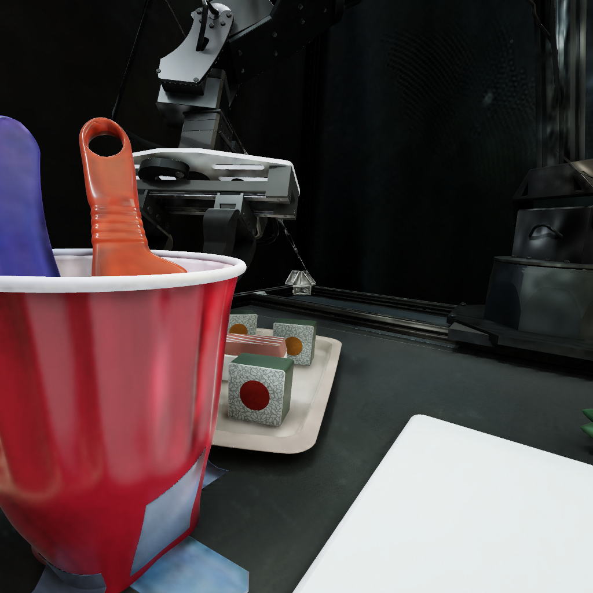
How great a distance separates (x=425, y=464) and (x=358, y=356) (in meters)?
0.19

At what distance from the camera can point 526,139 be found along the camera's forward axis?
61.0cm

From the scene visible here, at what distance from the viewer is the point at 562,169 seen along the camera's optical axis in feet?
1.25

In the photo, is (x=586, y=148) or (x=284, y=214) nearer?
(x=284, y=214)

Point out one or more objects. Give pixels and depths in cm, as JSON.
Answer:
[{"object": "sushi slice", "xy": [255, 386], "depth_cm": 22.3}, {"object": "orange-red utensil", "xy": [106, 185], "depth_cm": 17.3}]

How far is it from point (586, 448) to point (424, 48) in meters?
0.63

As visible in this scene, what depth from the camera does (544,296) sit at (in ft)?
1.23

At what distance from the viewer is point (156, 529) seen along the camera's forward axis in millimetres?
123

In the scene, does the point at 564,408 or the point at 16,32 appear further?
the point at 16,32

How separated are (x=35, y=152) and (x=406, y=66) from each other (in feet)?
2.10

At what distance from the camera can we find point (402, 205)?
656mm

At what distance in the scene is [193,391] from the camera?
0.12 meters

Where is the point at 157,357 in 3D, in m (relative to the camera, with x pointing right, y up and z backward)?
(-0.040, -0.017, -0.103)

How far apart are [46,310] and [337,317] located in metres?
0.46

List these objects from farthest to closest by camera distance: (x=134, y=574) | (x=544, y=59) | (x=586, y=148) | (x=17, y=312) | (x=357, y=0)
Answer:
(x=586, y=148) > (x=544, y=59) > (x=357, y=0) > (x=134, y=574) > (x=17, y=312)

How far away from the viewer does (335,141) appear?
70.5 centimetres

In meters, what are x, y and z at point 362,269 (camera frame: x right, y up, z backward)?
(0.133, 0.054, -0.728)

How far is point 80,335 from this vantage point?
93 mm
